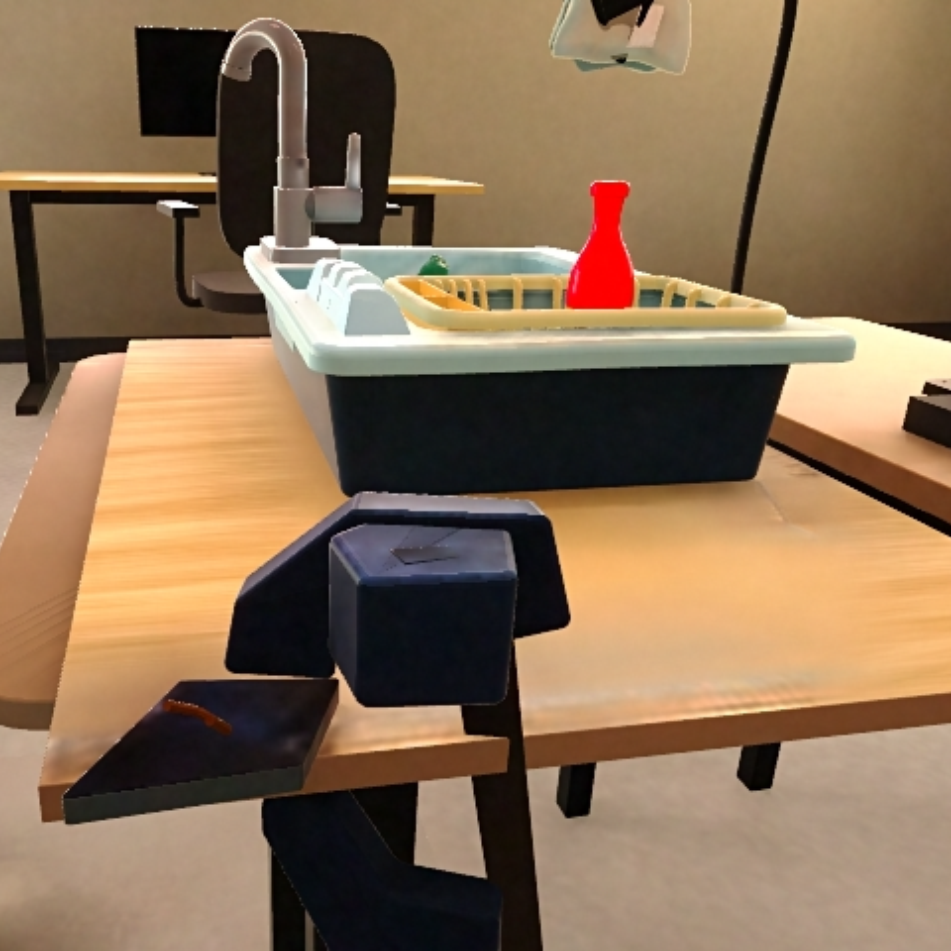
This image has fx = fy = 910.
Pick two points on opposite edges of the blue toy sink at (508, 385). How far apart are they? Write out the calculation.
Real size ≈ 30.4 cm
Opposite edges: (269, 328), (764, 447)
Size in the image = √((764 - 269)² + (447 - 328)²) = 509 px
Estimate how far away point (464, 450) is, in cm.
44.3
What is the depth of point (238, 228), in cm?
234.1
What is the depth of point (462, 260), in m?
0.760
